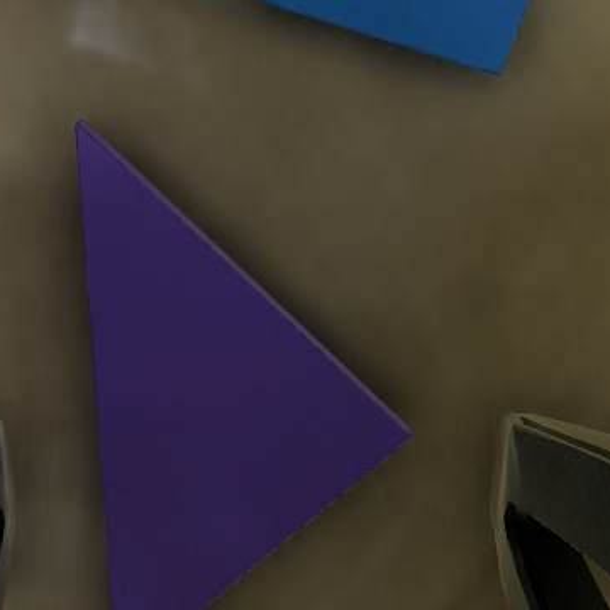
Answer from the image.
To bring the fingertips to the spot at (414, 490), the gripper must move 2 centimeters right, 1 centimeter down and 1 centimeter forward.
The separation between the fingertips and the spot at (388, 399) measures 2 centimeters.
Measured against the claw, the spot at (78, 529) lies left.
